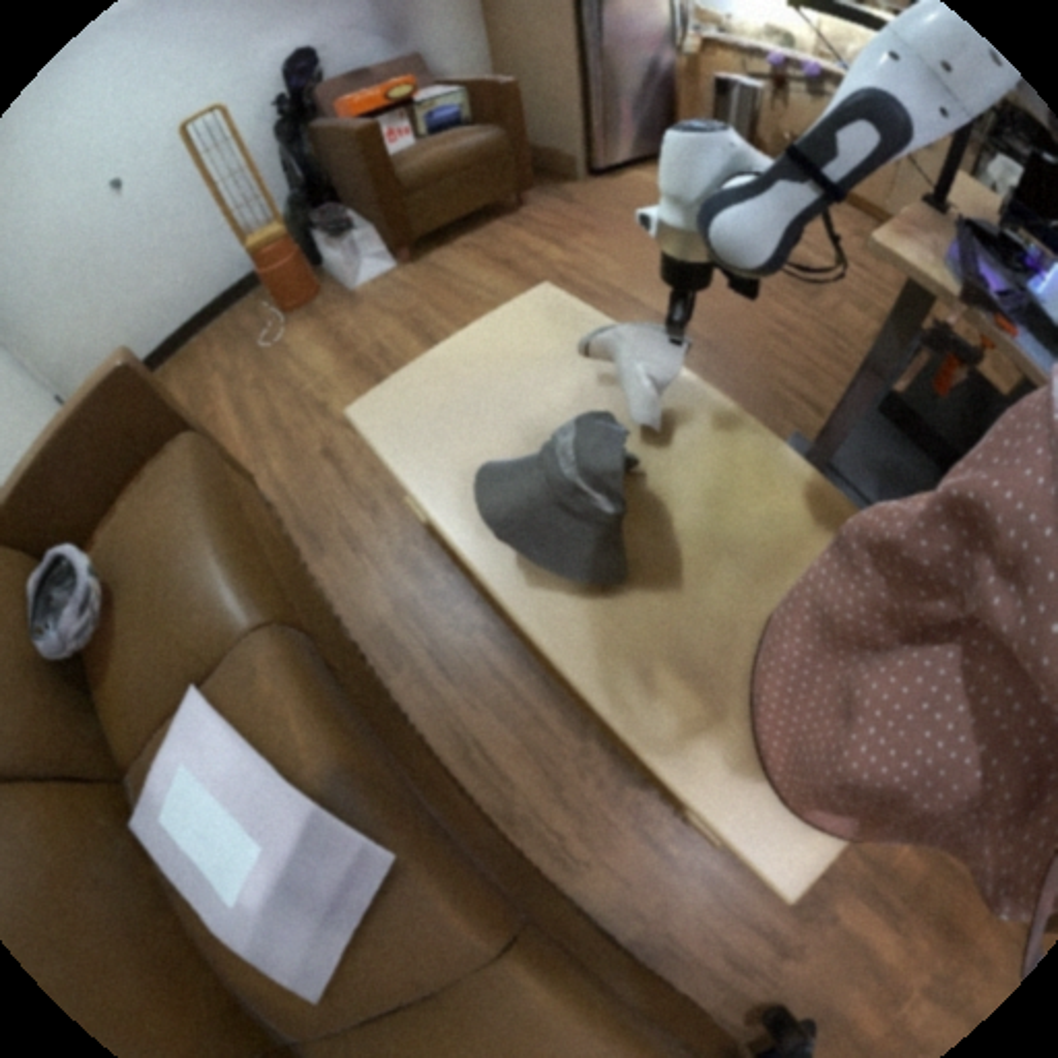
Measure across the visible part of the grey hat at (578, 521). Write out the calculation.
Actual size ≈ 19.1 cm
Edge pixels: (541, 448), (611, 584)
Size in the image = √((611 - 541)² + (584 - 448)²) = 153 px
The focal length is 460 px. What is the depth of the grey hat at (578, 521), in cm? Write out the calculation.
Distance from the camera = focal length × actual size / size in the image = 460 × 19.1 / 153 = 57.4 cm
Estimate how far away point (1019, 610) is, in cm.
13.4
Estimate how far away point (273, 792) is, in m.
0.471
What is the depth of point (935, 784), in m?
0.223
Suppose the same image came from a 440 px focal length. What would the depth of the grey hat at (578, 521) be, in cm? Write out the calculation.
Distance from the camera = focal length × actual size / size in the image = 440 × 19.1 / 153 = 54.9 cm
